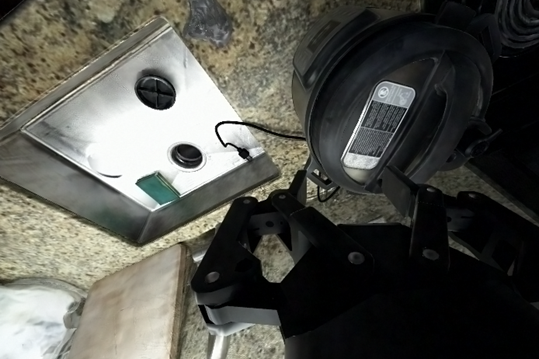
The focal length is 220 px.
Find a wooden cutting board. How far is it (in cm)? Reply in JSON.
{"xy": [109, 347], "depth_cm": 56.5}
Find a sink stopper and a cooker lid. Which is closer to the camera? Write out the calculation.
Sink stopper: at (147, 90), depth ≈ 50.7 cm
Cooker lid: at (410, 108), depth ≈ 23.8 cm
Compare the depths: 23.8 < 50.7
Answer: cooker lid
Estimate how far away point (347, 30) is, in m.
0.239
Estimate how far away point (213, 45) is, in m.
0.365
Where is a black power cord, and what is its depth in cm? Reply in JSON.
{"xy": [241, 154], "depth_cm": 66.5}
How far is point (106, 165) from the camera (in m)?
0.633
